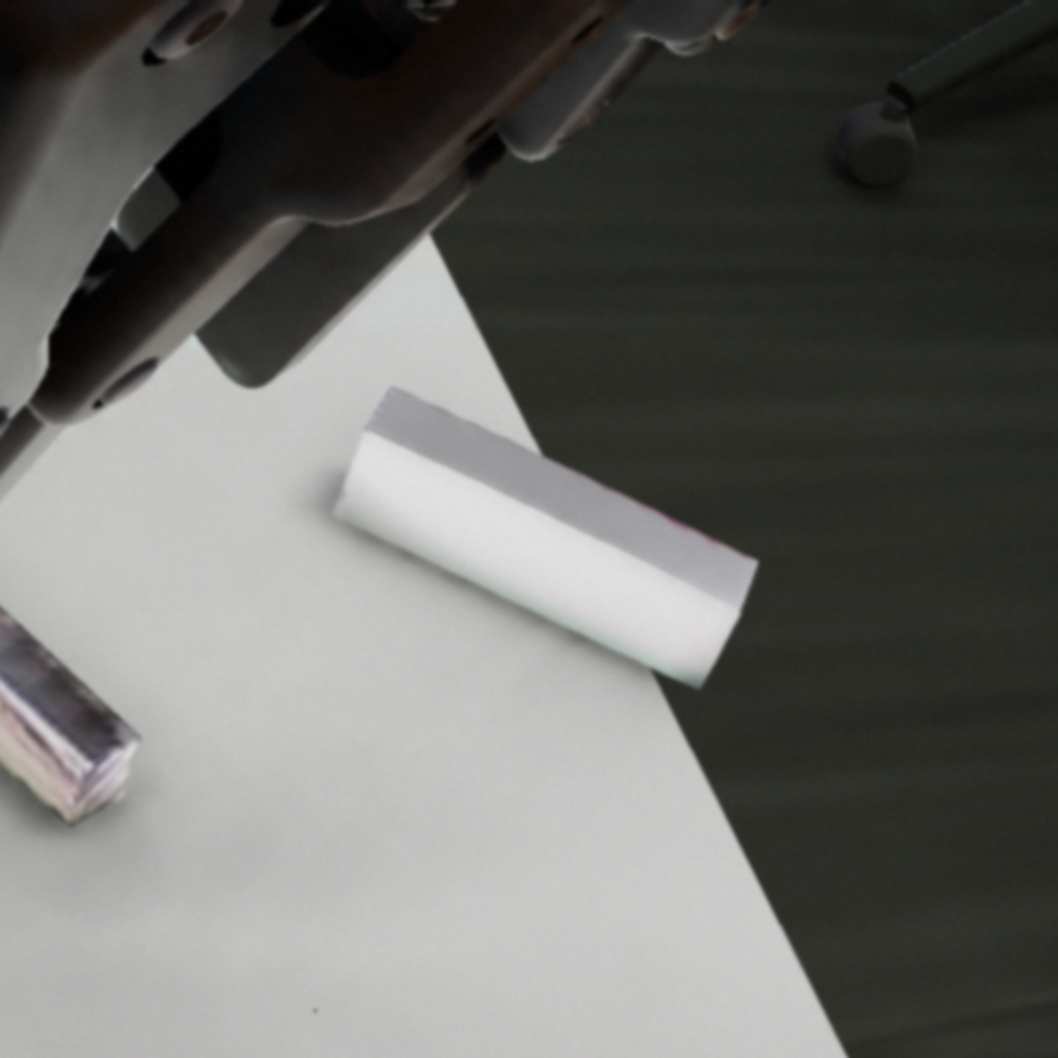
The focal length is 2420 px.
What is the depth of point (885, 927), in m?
1.39
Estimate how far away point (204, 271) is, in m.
0.15
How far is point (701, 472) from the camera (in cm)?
166.7
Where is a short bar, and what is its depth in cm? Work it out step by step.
Pixel: (636, 580)
Endpoints: (358, 447), (734, 627)
Apparent size = √((734 - 358)² + (627 - 447)²) = 417 px
True size ≈ 5.8 cm
Distance = focal length · true size / apparent size = 2420 · 5.8 / 417 = 33.7 cm
